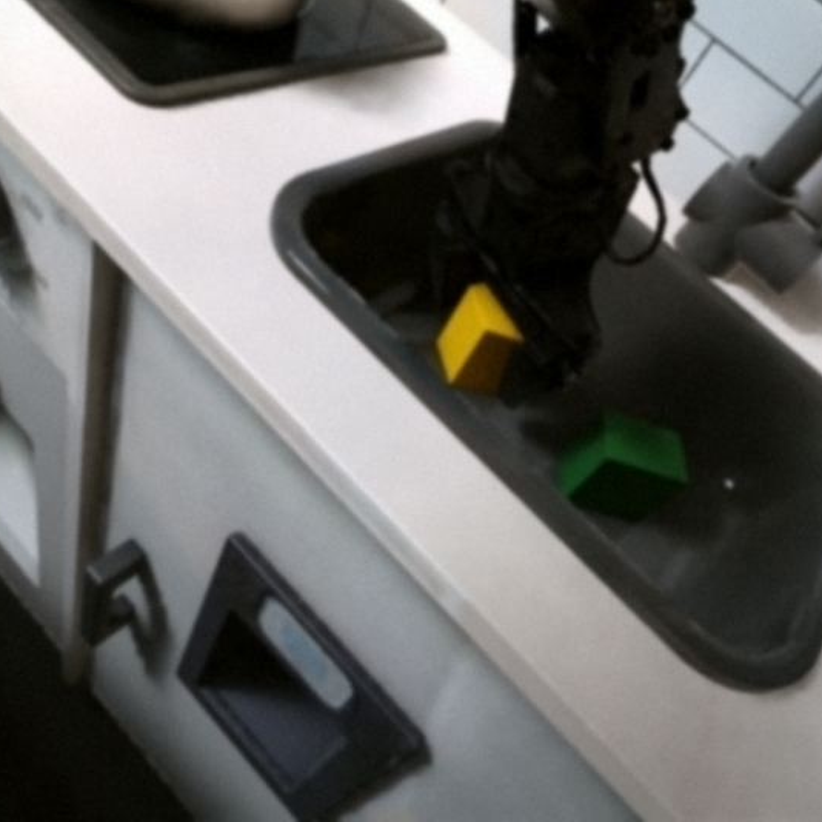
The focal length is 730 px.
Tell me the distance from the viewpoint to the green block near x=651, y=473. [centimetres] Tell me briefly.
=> About 29.5 cm from the camera.
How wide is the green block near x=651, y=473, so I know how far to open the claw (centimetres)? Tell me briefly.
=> 5.2 cm wide.
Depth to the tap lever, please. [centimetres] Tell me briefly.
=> I'd say 32.9 cm.
